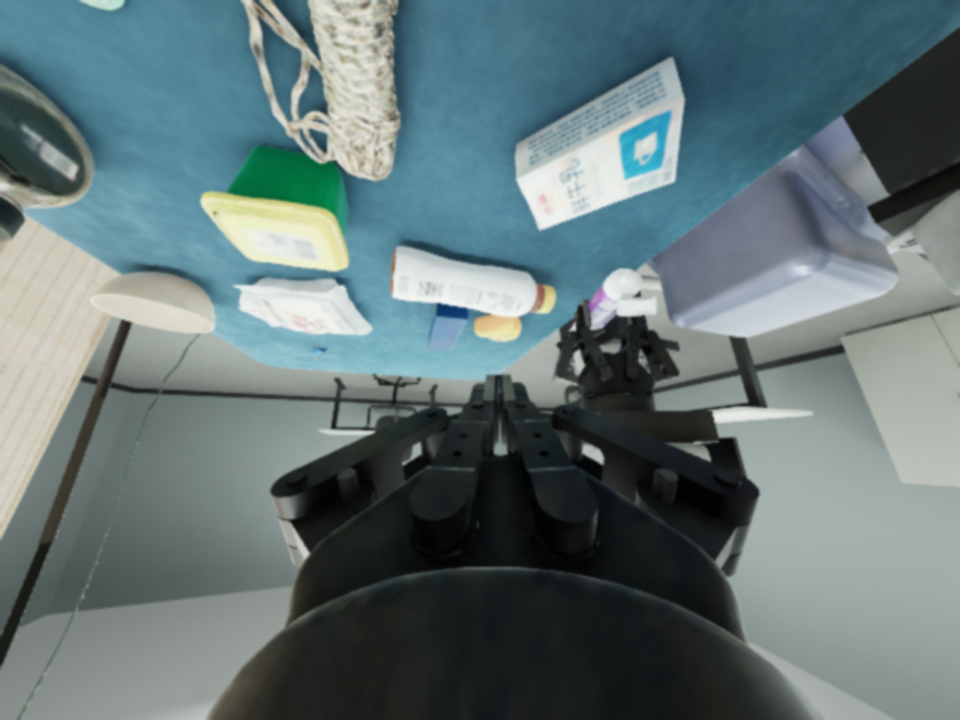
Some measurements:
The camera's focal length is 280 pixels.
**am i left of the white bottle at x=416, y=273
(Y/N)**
N

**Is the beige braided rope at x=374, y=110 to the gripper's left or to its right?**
left

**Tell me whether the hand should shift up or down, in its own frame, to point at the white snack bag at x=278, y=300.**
up

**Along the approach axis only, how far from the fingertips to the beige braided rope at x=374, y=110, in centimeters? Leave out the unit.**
7.0

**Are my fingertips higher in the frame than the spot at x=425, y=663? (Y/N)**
Y

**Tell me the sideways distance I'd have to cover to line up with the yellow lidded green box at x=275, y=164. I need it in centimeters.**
18.0 left

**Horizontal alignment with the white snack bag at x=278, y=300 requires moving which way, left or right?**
left

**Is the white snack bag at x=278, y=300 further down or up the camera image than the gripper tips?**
up

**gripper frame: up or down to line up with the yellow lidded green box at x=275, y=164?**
up

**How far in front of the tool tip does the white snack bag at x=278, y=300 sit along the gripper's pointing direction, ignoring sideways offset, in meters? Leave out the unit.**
0.257

